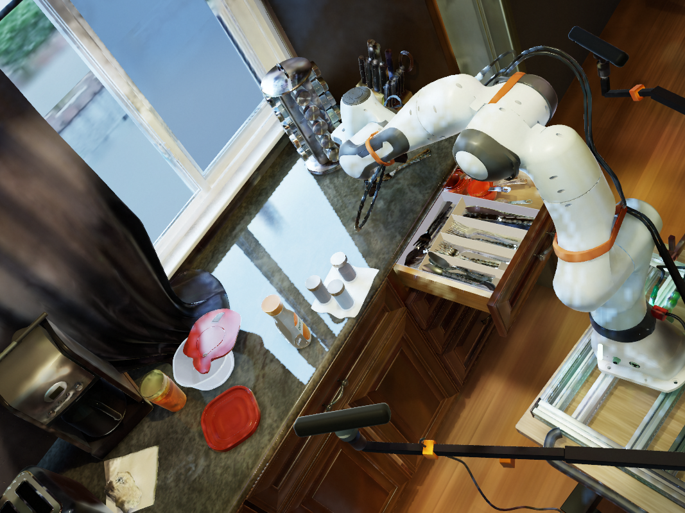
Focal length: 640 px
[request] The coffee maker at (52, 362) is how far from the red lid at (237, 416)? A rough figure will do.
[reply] 0.5 metres
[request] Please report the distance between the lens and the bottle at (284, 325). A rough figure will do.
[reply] 1.6 metres
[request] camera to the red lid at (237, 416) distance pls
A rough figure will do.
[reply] 1.6 metres
